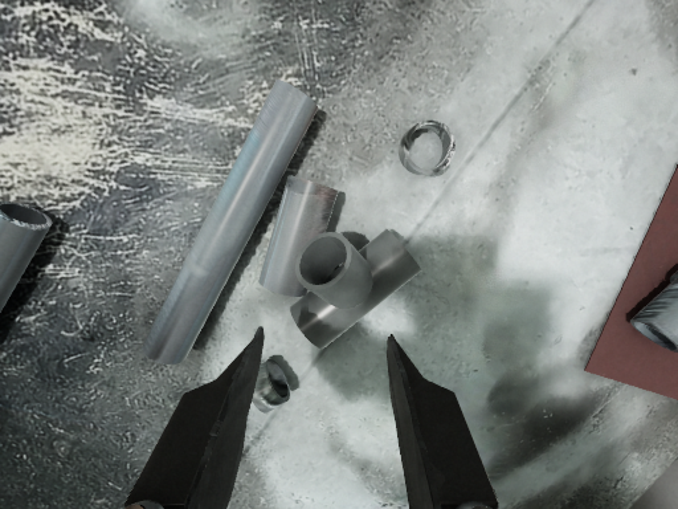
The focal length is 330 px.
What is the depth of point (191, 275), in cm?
15.1
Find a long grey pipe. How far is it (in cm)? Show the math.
Location: (208, 257)
Edge pixels: (161, 363), (299, 90)
Size in the image = √((299 − 161)² + (363 − 90)²) = 306 px
Physical size ≈ 14.2 cm
Depth = focal length × physical size / size in the image = 330 × 14.2 / 306 = 15.3 cm
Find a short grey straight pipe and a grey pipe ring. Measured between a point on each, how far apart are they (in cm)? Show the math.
Short grey straight pipe: at (313, 212), depth ≈ 14.6 cm
Grey pipe ring: at (448, 145), depth ≈ 15.9 cm
Difference across the image ≈ 7.4 cm
Depth difference = 15.9 − 14.6 = 1.3 cm
Total distance = √(difference across the image² + depth difference²) = √(7.4² + 1.3²) = 7.5 cm
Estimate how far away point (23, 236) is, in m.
0.15
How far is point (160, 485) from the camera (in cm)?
6.2
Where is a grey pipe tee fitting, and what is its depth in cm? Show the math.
Location: (371, 281)
Edge pixels: (291, 314), (393, 233)
Size in the image = √((393 − 291)² + (314 − 233)²) = 130 px
Physical size ≈ 6.2 cm
Depth = focal length × physical size / size in the image = 330 × 6.2 / 130 = 15.7 cm
